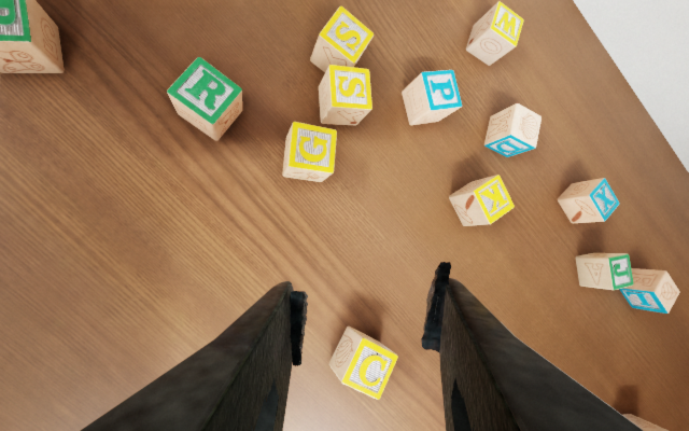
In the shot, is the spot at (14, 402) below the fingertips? yes
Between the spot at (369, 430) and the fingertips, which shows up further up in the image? the fingertips
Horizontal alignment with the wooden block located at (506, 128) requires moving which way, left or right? right
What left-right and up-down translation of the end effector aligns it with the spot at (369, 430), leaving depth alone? right 0.014 m, down 0.171 m
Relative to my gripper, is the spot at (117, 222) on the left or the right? left
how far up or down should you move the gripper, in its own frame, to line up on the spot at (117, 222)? down 0.022 m
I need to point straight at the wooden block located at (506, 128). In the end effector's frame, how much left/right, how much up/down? right 0.129 m, up 0.010 m
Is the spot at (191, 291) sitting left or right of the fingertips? left
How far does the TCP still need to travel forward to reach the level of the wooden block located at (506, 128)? about 0.187 m
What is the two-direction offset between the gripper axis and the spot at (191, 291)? left 0.100 m, down 0.064 m
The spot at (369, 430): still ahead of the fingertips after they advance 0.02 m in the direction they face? yes
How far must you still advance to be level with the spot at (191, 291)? about 0.073 m
